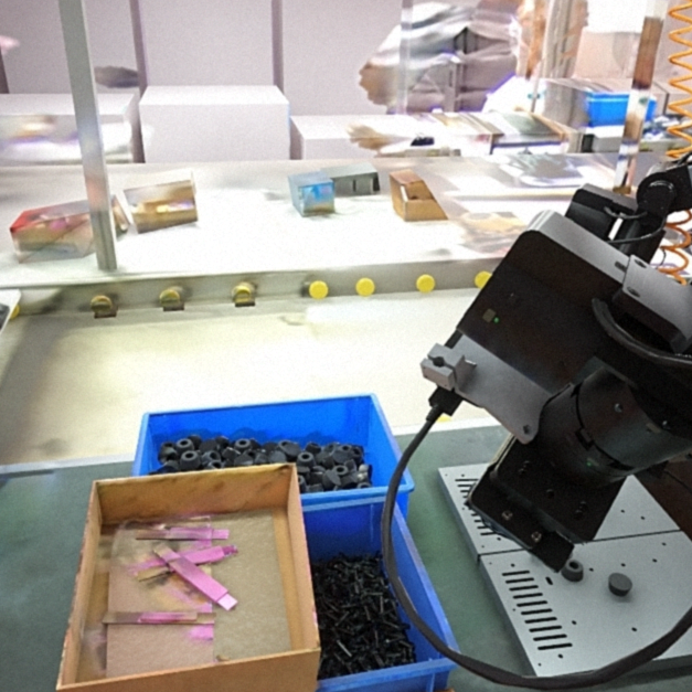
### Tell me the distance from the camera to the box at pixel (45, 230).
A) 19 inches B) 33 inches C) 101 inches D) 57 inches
D)

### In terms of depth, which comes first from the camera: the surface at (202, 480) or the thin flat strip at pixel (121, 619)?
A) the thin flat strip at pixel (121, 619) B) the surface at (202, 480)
A)

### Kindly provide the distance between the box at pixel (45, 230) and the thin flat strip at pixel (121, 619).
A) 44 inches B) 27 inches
A)

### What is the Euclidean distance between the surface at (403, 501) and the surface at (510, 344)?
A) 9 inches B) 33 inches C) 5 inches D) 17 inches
D)

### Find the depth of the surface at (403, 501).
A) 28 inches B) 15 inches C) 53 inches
A)

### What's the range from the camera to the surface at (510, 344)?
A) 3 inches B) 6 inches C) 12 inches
C)

